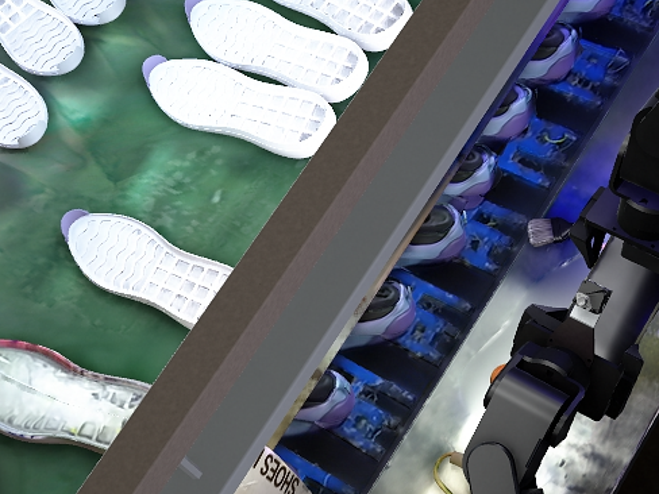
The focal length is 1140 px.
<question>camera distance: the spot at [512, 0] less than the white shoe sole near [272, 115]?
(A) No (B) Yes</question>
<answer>(B) Yes</answer>
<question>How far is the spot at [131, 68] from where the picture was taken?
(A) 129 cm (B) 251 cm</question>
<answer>(A) 129 cm</answer>
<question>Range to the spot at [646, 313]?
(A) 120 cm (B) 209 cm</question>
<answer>(A) 120 cm</answer>
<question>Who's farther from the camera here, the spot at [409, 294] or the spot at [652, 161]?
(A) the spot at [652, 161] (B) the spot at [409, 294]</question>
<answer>(B) the spot at [409, 294]</answer>
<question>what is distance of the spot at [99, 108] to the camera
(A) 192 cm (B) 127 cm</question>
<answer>(B) 127 cm</answer>
